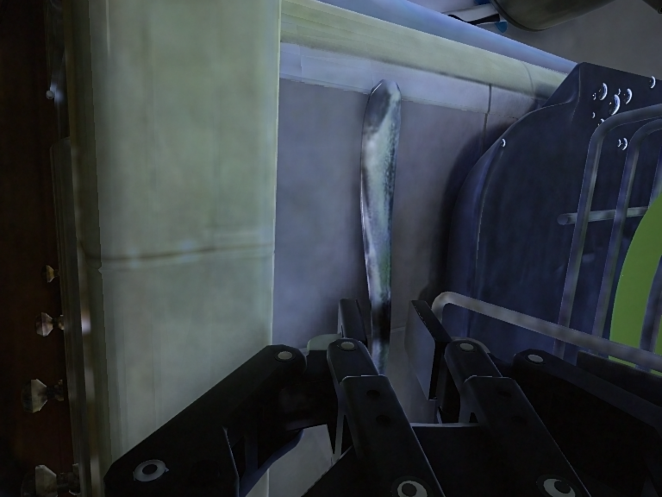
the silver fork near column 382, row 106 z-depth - 163 millimeters
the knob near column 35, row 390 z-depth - 358 millimeters
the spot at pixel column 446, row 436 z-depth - 96 millimeters
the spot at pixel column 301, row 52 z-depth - 144 millimeters
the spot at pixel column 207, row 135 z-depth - 124 millimeters
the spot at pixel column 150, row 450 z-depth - 83 millimeters
